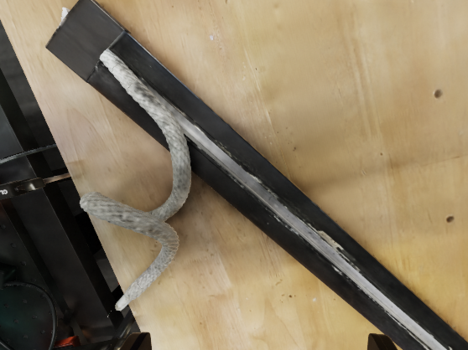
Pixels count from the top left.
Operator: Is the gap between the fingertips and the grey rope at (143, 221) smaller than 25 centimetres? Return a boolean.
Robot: true
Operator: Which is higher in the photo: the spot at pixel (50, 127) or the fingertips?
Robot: the spot at pixel (50, 127)
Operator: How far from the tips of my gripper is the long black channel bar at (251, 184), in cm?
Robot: 16.0 centimetres
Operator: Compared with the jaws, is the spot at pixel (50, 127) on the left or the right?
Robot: left
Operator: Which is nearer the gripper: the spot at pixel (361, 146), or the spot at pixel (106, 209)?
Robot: the spot at pixel (106, 209)
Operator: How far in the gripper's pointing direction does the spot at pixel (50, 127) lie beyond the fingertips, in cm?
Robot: 16.1 centimetres
